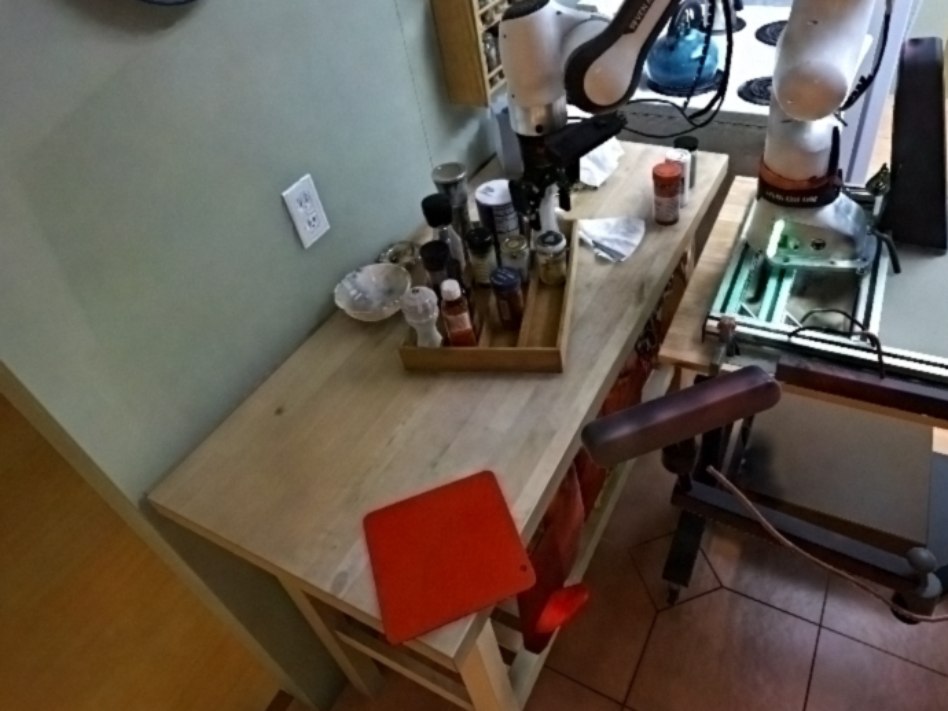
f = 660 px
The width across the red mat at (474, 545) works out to 19 centimeters.
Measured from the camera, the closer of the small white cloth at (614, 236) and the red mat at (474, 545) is the red mat.
